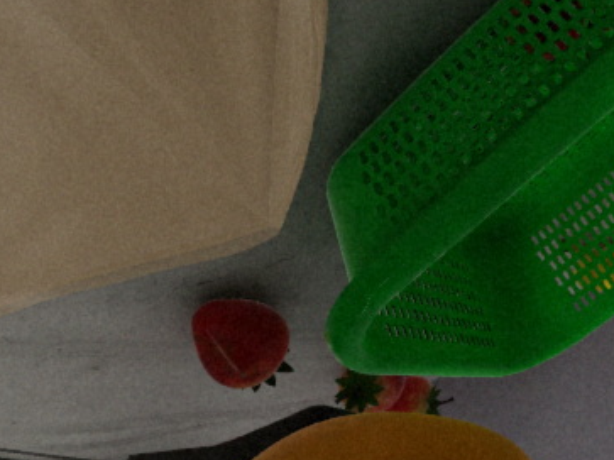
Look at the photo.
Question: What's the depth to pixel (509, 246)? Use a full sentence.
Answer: The distance between the lens and pixel (509, 246) is 45.5 cm.

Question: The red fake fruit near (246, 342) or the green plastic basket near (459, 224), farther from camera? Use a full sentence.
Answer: In terms of distance to the camera, between the red fake fruit near (246, 342) and the green plastic basket near (459, 224) the larger belongs to the red fake fruit.

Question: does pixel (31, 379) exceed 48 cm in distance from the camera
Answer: no

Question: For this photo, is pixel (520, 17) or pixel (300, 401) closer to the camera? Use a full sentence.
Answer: Depth-wise, of pixel (520, 17) and pixel (300, 401), the nearer is pixel (520, 17).

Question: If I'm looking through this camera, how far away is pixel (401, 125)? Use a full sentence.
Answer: The z-distance from the camera to pixel (401, 125) is 28.6 cm.

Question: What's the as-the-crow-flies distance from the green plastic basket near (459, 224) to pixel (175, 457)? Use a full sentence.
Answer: The vector from the green plastic basket near (459, 224) to pixel (175, 457) has a length of 13.2 cm.

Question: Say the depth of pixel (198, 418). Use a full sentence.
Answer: In this image, the depth of pixel (198, 418) is roughly 52.8 cm.

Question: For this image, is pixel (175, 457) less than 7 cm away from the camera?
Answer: no

